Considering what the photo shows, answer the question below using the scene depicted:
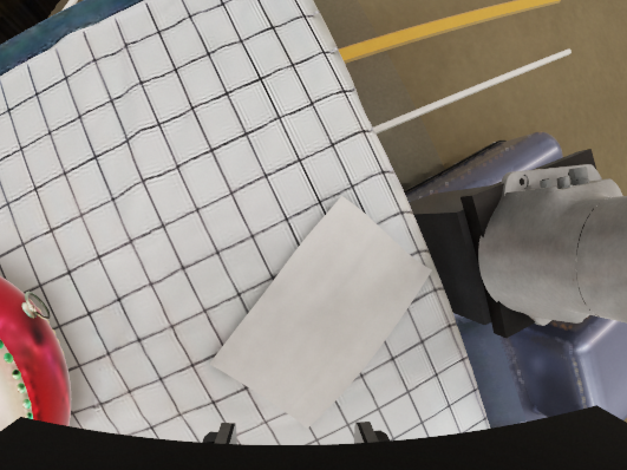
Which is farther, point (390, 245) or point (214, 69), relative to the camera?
point (390, 245)

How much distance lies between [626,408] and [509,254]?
1.225ft

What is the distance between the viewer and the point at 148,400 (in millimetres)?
426

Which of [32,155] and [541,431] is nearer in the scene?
[541,431]

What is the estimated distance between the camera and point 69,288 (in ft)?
1.34

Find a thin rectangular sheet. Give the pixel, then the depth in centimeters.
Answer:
(300,366), 45.4 centimeters

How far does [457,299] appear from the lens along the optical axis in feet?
1.81

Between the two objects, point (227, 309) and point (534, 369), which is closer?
point (227, 309)

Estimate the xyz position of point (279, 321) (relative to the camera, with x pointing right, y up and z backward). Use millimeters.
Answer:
(-34, -88, -445)

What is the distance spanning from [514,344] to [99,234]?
0.61m

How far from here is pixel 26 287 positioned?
0.40 metres

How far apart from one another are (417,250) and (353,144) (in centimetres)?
13.3

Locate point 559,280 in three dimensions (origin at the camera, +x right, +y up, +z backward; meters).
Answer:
(0.221, -0.044, -0.358)

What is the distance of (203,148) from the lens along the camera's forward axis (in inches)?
16.90

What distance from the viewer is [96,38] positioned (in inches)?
15.85

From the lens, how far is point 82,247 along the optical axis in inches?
16.12

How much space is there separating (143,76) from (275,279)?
0.25 m

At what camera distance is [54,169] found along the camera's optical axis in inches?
15.78
